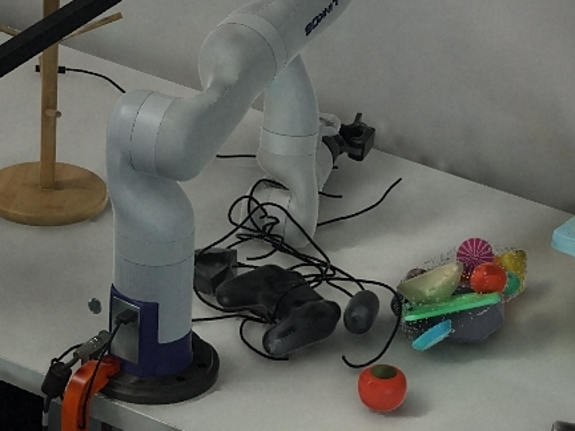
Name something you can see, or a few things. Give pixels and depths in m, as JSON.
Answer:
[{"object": "wooden mug tree", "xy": [56, 201], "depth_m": 3.264}]

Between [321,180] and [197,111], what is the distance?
1.856ft

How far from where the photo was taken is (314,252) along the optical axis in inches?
126.81

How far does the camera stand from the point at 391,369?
2884 millimetres

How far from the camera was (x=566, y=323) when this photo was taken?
121.84 inches

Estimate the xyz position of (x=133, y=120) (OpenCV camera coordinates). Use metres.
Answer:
(-0.168, -0.104, 2.758)

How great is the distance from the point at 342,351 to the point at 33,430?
117.5cm

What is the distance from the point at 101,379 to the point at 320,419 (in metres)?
0.253

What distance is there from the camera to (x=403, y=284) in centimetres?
303.5

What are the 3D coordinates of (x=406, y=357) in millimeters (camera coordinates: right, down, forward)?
(142, 169, 2999)

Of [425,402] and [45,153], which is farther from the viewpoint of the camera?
[45,153]

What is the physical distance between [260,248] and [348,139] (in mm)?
288

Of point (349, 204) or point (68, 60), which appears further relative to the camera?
point (68, 60)

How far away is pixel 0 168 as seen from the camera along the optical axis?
3377 mm

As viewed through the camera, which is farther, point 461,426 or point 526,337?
point 526,337

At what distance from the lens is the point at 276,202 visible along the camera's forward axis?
3195 millimetres

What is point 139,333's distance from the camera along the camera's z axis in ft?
9.375

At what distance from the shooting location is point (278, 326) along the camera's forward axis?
2.968 m
